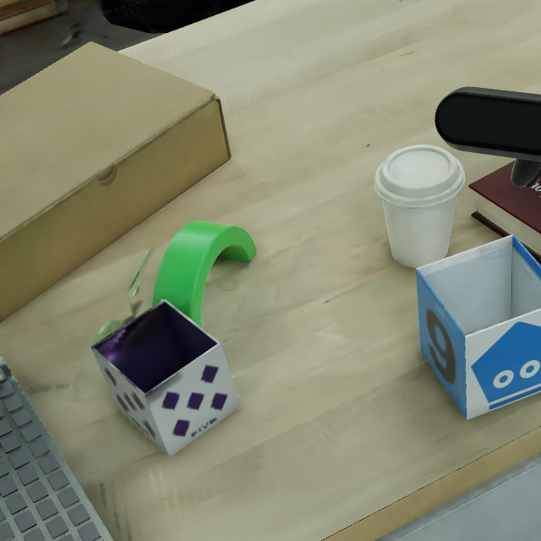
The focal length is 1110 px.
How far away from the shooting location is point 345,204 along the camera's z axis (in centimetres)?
113.8

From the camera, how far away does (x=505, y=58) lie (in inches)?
51.49

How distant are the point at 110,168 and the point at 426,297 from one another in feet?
1.222

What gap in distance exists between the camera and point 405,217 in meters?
1.003

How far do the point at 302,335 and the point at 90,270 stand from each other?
0.802 feet

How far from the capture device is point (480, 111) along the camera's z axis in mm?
502

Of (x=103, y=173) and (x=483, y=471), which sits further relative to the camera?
(x=103, y=173)

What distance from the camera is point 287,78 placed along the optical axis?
1.342 meters

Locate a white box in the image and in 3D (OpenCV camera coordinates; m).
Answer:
[199, 390], at (-0.057, 0.097, 0.901)

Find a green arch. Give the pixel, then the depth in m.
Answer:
[205,245], 1.005 m

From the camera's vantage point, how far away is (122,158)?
110.9 cm

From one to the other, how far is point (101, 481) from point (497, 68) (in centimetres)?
69.3

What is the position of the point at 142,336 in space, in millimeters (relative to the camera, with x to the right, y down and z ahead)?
(-109, 56, 944)

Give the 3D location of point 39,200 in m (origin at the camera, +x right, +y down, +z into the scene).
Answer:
(-0.222, -0.067, 1.071)

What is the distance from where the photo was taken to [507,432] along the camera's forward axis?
0.885 meters

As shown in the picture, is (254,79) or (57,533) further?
(254,79)

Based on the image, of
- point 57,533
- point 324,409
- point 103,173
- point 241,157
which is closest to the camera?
point 57,533

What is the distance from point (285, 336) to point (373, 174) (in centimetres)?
25.1

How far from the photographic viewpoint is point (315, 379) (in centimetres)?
95.7
